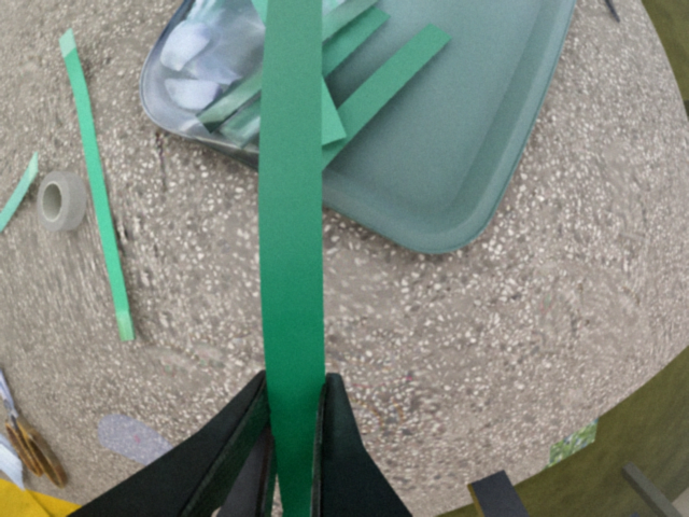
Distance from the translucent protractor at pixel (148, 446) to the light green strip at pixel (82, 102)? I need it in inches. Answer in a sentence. In the real scene, the light green strip at pixel (82, 102) and the translucent protractor at pixel (148, 446) are separated by 10.5 inches, point to point.
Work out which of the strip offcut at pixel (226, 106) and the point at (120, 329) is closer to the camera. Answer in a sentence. Between the strip offcut at pixel (226, 106) and the point at (120, 329), the one that comes first in depth is the strip offcut at pixel (226, 106).
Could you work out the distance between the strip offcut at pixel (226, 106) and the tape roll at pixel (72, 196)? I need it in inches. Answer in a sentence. The vector from the strip offcut at pixel (226, 106) to the tape roll at pixel (72, 196) has a length of 4.8 inches.
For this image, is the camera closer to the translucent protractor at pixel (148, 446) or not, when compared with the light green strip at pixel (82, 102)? No.
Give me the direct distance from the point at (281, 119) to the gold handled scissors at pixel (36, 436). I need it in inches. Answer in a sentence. The actual distance between the point at (281, 119) and the gold handled scissors at pixel (36, 436) is close to 16.8 inches.
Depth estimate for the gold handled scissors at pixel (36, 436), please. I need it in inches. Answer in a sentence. The range from the camera to the gold handled scissors at pixel (36, 436) is 7.7 inches.
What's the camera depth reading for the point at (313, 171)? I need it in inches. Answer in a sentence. The z-distance from the camera to the point at (313, 171) is 3.0 inches.
